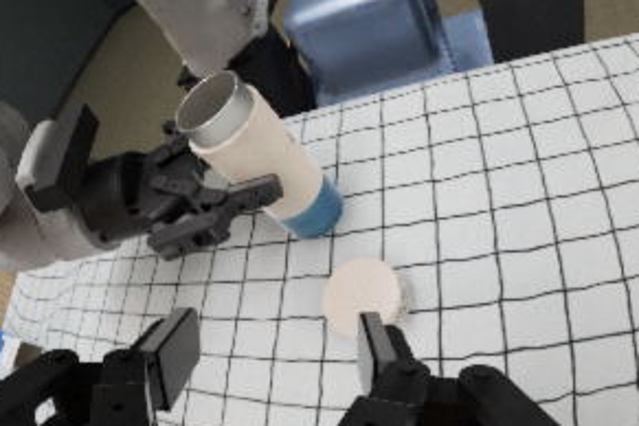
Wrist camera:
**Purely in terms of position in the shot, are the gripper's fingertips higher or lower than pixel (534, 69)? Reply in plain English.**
In the shot, the gripper's fingertips appear lower than pixel (534, 69).

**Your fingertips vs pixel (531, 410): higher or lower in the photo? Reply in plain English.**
The fingertips are higher in the photo.

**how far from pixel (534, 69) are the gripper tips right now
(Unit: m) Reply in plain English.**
The fingertips are 0.354 meters from pixel (534, 69).

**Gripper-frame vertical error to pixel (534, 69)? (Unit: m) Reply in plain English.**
It's 0.147 meters up in the gripper's frame.

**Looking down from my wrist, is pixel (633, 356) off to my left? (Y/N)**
N

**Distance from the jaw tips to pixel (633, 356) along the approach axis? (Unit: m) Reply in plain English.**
0.050 meters forward.

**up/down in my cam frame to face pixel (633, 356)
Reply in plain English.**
Down, in the camera frame.

